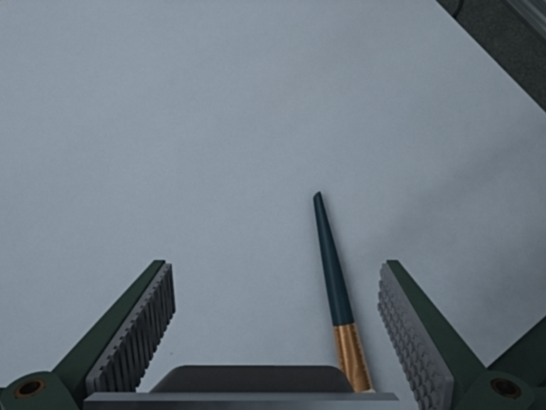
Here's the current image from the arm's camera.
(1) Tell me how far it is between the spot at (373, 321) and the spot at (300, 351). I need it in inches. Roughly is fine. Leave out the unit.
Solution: 2
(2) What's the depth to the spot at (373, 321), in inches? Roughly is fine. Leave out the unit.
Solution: 12
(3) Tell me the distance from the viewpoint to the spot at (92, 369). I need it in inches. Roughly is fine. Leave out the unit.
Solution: 4
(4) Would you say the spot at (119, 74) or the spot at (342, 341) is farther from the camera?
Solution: spot at (119, 74)
